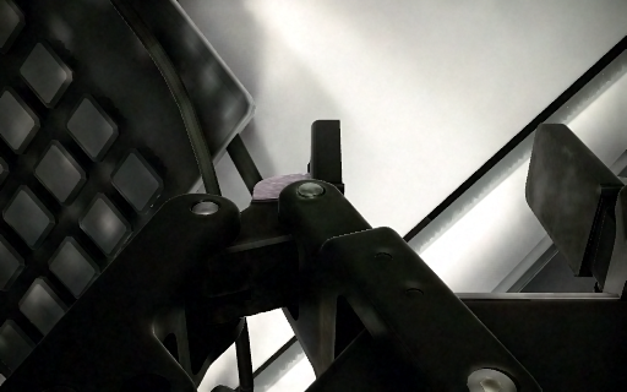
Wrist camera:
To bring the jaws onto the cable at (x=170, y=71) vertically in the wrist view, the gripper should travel 0.4 inches up.
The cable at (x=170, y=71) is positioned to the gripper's left.
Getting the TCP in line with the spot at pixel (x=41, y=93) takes 4.4 inches to the left and 0.2 inches up.
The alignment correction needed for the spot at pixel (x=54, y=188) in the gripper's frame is 4.4 inches to the left and 0.9 inches down.
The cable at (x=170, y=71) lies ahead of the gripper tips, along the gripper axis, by 1.5 inches.
